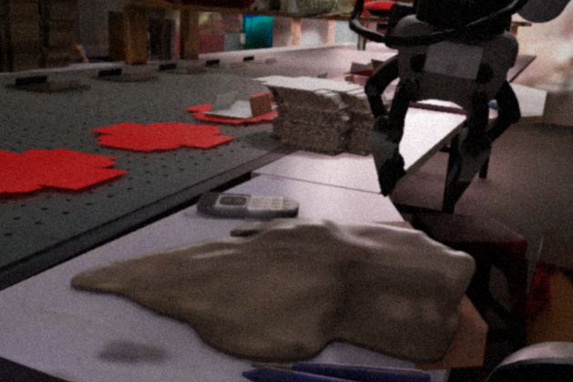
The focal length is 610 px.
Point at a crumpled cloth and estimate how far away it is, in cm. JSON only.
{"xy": [279, 317], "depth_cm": 38.0}
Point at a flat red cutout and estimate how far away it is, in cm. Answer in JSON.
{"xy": [11, 174], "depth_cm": 65.4}
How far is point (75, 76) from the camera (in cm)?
148.0
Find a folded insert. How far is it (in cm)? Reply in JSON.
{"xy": [234, 111], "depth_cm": 110.0}
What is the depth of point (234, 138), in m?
0.908
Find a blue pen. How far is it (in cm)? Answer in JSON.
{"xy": [283, 376], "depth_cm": 31.1}
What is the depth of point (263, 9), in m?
1.611
